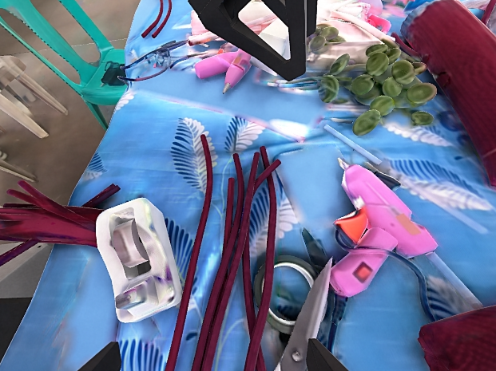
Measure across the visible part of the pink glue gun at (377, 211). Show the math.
Actual size ~ 6.6 cm
Edge pixels: (348, 242), (395, 194)
Size in pixels = sqrt((395 - 348)**2 + (242 - 194)**2) = 67 px
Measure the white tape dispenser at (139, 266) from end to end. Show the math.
Actual size ~ 10.1 cm
Edge pixels: (122, 204), (153, 314)
Size in pixels = sqrt((153 - 122)**2 + (314 - 204)**2) = 114 px
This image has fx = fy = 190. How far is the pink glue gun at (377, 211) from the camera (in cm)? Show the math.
Depth = focal length * actual size / size in pixels = 190 * 6.6 / 67 = 18.7 cm
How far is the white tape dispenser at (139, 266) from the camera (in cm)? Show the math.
Depth = focal length * actual size / size in pixels = 190 * 10.1 / 114 = 16.8 cm
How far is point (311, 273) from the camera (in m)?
0.17
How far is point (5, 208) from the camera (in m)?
0.22
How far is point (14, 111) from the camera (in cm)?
116.2
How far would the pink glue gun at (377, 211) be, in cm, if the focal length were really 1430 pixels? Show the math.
Depth = focal length * actual size / size in pixels = 1430 * 6.6 / 67 = 140.9 cm
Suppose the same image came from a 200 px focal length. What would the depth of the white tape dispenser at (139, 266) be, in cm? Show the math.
Depth = focal length * actual size / size in pixels = 200 * 10.1 / 114 = 17.7 cm
